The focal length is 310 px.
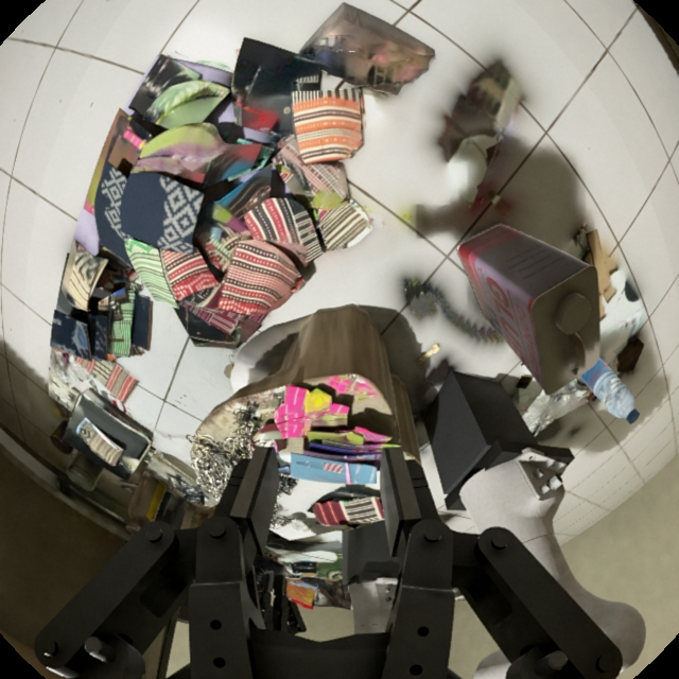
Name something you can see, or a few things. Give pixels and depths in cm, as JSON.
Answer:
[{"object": "glue tin", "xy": [532, 279], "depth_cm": 29.8}, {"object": "dark grey rectangular container", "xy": [118, 430], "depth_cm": 63.9}]

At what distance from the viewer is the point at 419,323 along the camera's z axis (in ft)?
1.81

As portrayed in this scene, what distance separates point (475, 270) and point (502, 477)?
12.68 inches

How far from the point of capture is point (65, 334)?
434 mm

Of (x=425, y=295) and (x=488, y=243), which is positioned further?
(x=425, y=295)

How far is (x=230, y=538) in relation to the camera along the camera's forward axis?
2.65 inches

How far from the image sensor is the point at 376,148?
0.40 m

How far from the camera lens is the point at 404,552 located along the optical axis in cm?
7.2

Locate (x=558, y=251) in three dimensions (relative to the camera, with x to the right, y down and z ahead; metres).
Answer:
(0.271, -0.108, 0.306)

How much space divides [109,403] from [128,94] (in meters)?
0.73

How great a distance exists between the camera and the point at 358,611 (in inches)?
25.18

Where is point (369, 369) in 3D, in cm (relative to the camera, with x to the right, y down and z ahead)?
(3.8, 3.8, 38.1)

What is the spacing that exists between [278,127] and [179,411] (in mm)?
634

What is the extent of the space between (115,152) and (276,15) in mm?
323

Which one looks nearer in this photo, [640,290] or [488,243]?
[488,243]

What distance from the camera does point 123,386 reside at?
2.037 feet

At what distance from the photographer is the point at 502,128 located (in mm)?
371

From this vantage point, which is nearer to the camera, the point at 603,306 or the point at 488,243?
the point at 488,243
